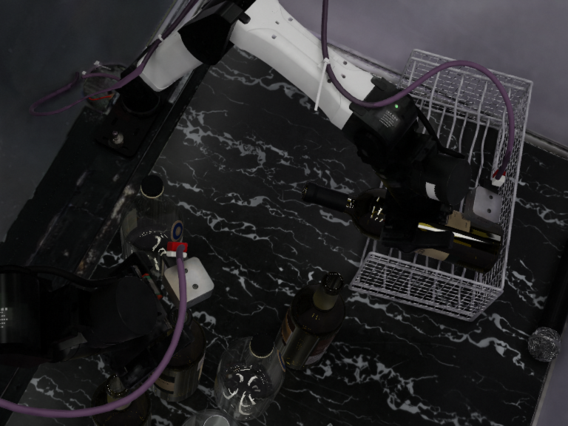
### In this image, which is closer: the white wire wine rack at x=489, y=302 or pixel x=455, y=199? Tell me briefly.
Pixel x=455, y=199 is nearer.

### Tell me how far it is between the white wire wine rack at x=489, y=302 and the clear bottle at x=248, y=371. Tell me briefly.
Roughly 0.40m.

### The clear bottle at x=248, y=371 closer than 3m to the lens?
Yes

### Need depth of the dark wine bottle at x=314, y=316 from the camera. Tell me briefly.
Approximately 1.18m.

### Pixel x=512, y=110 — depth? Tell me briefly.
1.09m.

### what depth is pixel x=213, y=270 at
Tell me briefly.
Pixel x=213, y=270 sits about 1.41m away.

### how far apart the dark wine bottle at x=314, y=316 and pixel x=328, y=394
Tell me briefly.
They're about 0.22m apart.

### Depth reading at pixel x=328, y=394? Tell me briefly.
Approximately 1.35m.

